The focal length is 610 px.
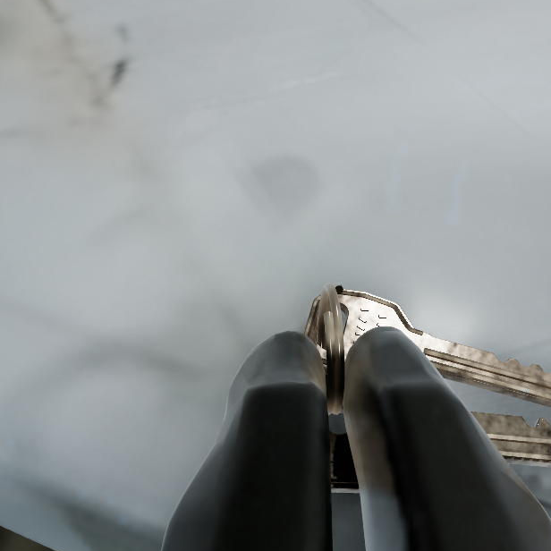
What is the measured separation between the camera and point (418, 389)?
71 millimetres

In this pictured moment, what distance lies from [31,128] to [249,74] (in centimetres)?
7.2

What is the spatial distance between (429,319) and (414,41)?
125 millimetres

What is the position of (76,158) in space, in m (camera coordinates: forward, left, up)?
(0.174, 0.057, 0.034)

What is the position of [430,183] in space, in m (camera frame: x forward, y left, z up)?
(0.172, -0.044, 0.026)

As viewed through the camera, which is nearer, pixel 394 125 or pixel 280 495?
pixel 280 495

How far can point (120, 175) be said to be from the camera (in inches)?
6.70

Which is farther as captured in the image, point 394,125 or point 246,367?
point 394,125

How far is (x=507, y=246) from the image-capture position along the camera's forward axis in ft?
0.52

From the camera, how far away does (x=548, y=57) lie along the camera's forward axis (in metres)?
0.22

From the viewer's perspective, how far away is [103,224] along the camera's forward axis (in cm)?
15.9

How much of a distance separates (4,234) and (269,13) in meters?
0.13

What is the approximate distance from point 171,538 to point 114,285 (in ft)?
0.30

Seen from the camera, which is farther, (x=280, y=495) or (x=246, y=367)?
(x=246, y=367)

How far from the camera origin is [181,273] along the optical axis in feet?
0.49

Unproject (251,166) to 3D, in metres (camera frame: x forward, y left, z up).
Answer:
(0.174, 0.007, 0.031)

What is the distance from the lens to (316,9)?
23.3 centimetres

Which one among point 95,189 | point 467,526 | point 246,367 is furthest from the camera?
point 95,189

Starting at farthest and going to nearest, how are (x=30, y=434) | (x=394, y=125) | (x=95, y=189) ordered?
(x=394, y=125) > (x=95, y=189) > (x=30, y=434)

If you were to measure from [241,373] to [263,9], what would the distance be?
0.18 meters

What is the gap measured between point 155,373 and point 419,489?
0.08m

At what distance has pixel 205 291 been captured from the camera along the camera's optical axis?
14.6 centimetres

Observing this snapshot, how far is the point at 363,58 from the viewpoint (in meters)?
0.21
